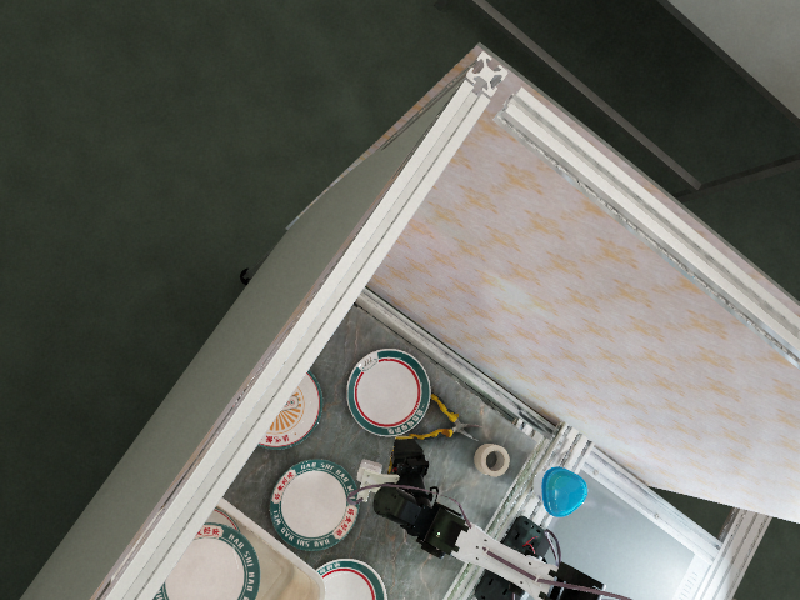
Compared to 0.3 feet, is the white plate located at (389, 388) wider? Format: JSON
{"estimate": true}

